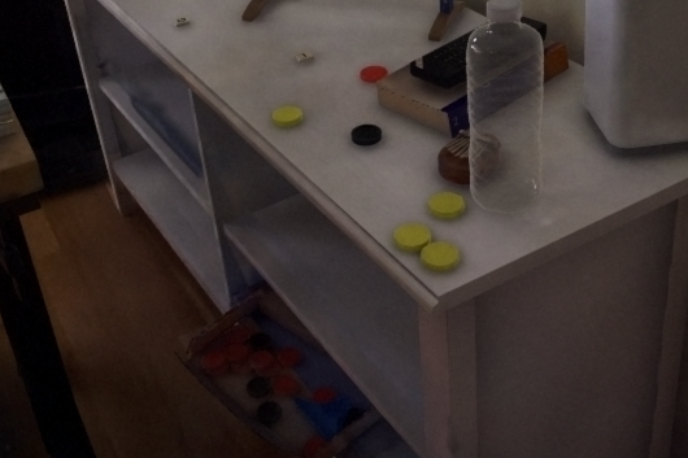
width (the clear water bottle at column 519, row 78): 6 cm
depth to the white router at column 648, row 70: 89 cm
